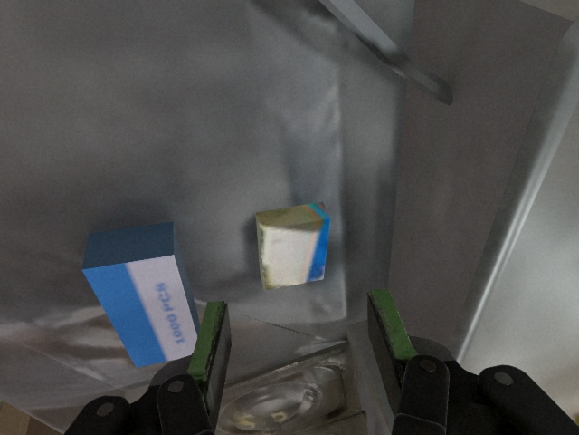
Give me the range from the camera to the small white block at (285, 260).
A: 19.7 cm B: 13.4 cm
Answer: A
Give me the range from the camera to the point at (370, 315).
A: 7.2 cm B: 61.3 cm C: 30.1 cm D: 14.7 cm
Answer: D
Give me the range from the camera to the point at (325, 238).
A: 19.3 cm B: 8.9 cm
Answer: A
